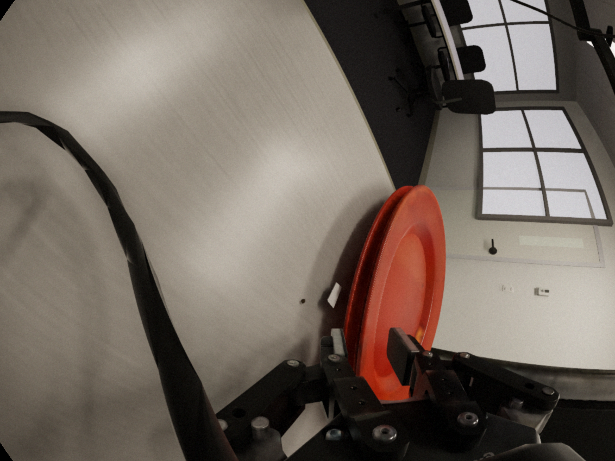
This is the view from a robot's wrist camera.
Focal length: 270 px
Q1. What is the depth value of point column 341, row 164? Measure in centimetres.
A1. 19.1

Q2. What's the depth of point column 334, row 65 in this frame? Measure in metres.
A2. 0.180

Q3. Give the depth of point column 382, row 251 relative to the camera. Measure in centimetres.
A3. 17.0

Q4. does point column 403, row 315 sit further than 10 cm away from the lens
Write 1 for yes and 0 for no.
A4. 1

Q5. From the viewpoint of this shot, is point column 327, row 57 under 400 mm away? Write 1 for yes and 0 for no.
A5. 1

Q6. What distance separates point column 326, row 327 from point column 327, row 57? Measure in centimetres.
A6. 20.4

